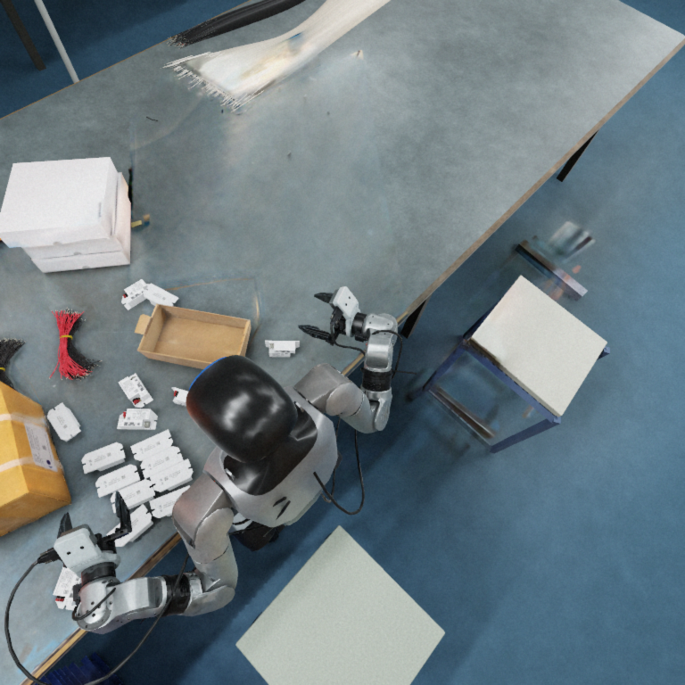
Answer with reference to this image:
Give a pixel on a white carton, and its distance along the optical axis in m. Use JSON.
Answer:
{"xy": [29, 200], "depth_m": 1.052}

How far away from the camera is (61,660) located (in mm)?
1434

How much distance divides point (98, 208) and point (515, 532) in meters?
1.746

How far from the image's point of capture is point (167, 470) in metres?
0.951

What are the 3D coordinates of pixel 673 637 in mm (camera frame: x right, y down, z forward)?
(1186, 1055, 1610)

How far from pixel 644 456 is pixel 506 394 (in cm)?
61.5

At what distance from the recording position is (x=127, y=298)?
1116mm

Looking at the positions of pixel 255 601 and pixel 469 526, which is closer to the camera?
pixel 255 601

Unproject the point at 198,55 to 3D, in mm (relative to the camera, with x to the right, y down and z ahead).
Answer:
(-499, -993, 1556)

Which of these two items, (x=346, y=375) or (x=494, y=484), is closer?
(x=346, y=375)

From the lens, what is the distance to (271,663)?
1.046 metres

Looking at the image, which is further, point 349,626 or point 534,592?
point 534,592

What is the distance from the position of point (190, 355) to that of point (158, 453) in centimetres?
24.4

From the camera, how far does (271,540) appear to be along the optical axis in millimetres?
1601

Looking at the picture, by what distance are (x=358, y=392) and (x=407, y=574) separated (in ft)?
3.660

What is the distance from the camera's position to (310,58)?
1.612 m

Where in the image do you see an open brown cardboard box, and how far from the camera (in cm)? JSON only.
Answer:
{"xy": [181, 326], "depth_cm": 112.1}

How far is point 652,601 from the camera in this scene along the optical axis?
1.654 metres

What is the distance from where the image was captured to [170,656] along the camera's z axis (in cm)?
146.2
